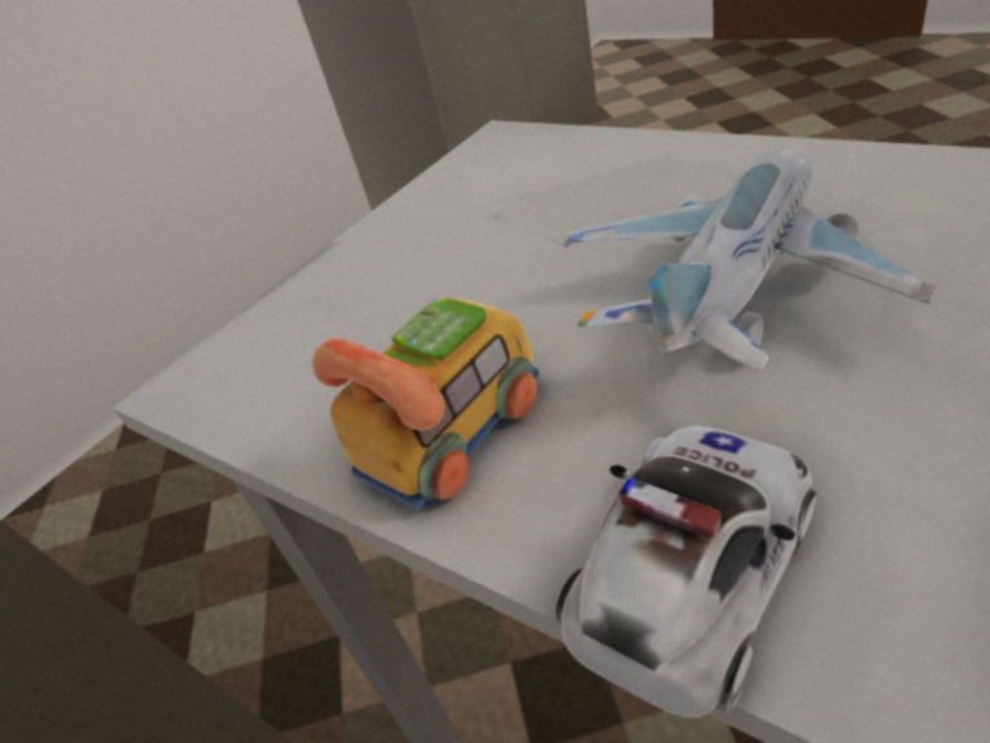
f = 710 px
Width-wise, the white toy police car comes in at 7.3 centimetres.
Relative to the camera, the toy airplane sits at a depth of 37.4 centimetres.
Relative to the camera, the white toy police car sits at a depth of 25.9 centimetres.
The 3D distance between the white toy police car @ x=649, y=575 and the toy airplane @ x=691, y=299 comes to 16.9 centimetres.
